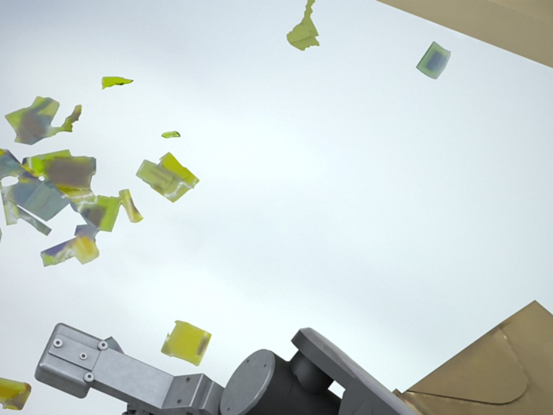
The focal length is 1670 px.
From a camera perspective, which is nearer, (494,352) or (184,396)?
(184,396)

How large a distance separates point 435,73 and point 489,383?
0.40 metres

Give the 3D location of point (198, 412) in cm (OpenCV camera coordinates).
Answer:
(-5.7, 15.2, 123.7)

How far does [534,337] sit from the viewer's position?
1492mm

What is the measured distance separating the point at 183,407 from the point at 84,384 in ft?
0.25

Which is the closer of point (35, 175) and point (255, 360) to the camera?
point (255, 360)

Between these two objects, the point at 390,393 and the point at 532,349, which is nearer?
the point at 390,393

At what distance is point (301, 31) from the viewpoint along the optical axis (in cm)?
172.6

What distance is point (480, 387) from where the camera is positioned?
1.43 metres

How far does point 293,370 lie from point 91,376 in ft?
0.51

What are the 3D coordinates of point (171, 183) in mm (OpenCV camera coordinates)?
(-102, -23, 1611)

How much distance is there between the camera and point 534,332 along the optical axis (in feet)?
4.91

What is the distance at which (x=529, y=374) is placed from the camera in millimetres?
1457

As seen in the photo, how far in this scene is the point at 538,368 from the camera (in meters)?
1.47

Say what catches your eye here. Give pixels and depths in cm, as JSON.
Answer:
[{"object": "green plastic chip", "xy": [437, 52], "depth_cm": 172.5}, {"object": "yellow plastic chip", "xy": [192, 342], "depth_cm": 151.1}]

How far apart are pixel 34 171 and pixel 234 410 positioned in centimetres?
49.1

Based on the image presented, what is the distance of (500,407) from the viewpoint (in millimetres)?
1422

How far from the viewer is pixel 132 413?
1423mm
